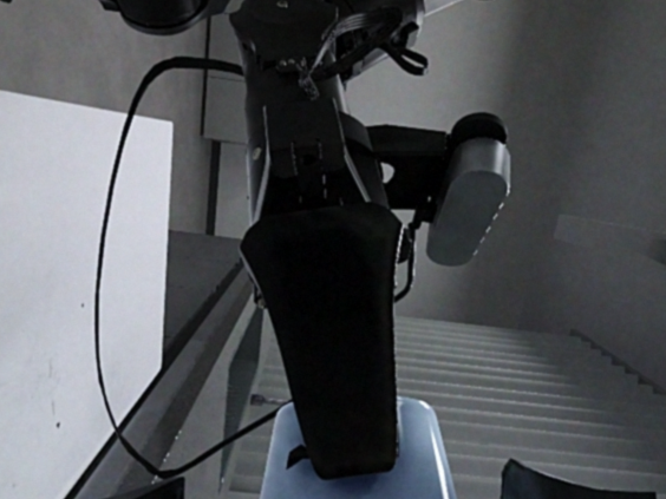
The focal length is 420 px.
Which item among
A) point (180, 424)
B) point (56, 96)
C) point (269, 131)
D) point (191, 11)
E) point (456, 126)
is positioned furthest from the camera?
point (56, 96)

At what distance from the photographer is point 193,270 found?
1.594 metres

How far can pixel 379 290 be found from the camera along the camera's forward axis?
12.3cm

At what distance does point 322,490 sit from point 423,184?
15.0 cm

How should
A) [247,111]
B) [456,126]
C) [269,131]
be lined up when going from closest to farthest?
1. [269,131]
2. [456,126]
3. [247,111]

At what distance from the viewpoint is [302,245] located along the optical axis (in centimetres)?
12.4

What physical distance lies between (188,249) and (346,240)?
1.885 meters

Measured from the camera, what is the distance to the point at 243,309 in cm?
122.9

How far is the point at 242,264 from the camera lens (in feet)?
5.954

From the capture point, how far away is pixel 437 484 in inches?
4.68

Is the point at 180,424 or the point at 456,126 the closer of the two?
the point at 456,126

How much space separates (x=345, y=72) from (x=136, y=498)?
239mm

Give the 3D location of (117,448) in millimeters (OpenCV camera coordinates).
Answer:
(-332, 307, 647)

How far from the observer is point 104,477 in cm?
59.0

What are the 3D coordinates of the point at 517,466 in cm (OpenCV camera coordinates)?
(5.4, 6.4, 12.2)

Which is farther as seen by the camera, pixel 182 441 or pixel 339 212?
pixel 182 441

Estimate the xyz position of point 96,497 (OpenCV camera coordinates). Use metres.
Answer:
(-0.314, 0.329, 0.556)

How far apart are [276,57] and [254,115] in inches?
1.30

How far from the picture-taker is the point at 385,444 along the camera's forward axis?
109 millimetres

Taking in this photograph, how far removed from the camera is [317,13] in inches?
9.09

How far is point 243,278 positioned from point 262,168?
1.430 m

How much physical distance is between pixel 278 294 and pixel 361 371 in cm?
3.2
